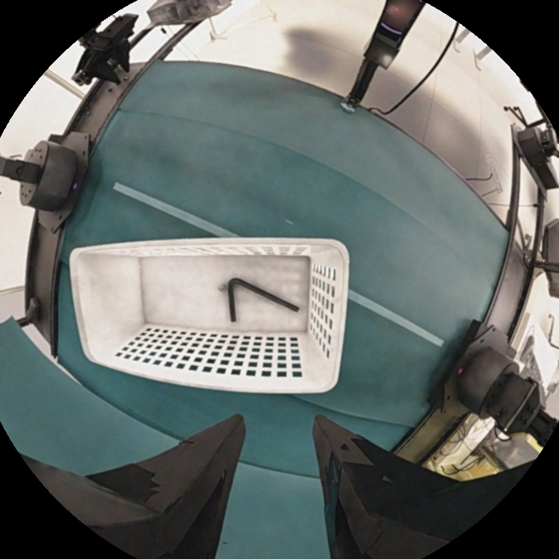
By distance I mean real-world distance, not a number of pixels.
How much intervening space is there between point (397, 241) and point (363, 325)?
135mm

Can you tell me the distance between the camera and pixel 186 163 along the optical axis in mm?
271

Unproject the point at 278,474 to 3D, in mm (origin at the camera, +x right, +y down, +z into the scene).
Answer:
(-2, 426, 335)

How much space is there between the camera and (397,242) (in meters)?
0.28

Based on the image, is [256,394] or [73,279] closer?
[73,279]

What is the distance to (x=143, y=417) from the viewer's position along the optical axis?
1.111 feet

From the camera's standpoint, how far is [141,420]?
340 millimetres

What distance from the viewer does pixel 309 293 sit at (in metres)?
0.29

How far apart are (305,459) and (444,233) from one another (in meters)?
0.51

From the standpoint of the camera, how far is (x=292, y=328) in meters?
0.30

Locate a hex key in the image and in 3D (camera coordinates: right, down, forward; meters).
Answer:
(233, 281), at (-0.061, 0.002, 0.281)

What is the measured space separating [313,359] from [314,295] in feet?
0.25

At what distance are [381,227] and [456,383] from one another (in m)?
0.33

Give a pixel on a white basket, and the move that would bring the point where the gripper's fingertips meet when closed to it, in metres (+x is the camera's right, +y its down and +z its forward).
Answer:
(190,276), offset (-0.127, -0.063, 0.219)

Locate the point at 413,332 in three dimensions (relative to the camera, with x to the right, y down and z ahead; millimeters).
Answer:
(220, 87, 302)

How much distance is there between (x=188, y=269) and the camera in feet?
0.94

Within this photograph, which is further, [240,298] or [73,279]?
[240,298]

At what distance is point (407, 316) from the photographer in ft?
0.98

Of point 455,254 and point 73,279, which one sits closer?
point 73,279
